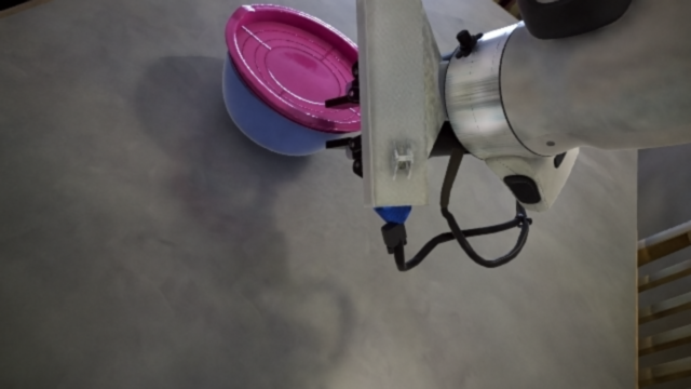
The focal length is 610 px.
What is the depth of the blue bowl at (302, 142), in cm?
58.9
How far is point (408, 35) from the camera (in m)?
0.382
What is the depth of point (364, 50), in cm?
38.0
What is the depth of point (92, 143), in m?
0.526
